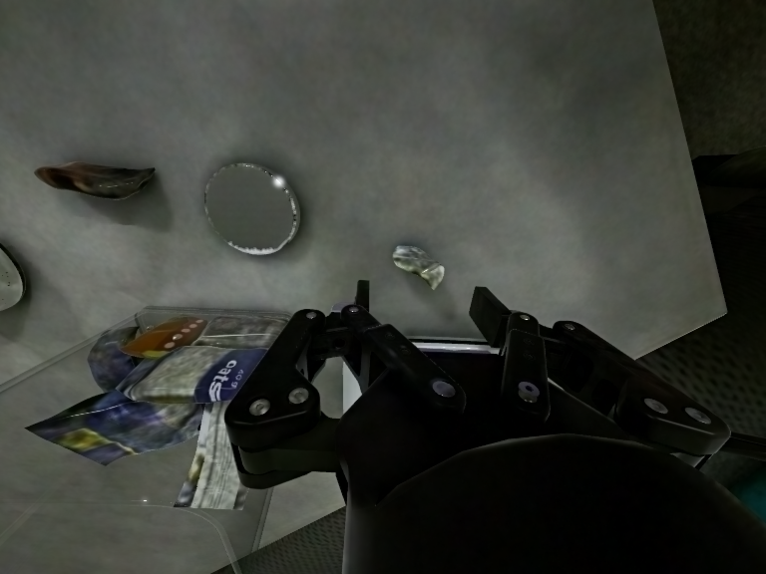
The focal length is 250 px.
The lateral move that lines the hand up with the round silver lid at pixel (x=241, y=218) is 0.125m to the left.
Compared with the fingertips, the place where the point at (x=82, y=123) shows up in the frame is higher.
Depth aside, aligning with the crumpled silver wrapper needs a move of 0.008m to the right and 0.011m up.
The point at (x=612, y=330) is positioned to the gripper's right.
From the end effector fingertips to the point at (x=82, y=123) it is 0.248m.
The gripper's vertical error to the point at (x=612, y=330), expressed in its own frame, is 0.071m down.
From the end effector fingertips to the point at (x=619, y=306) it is 0.214m.
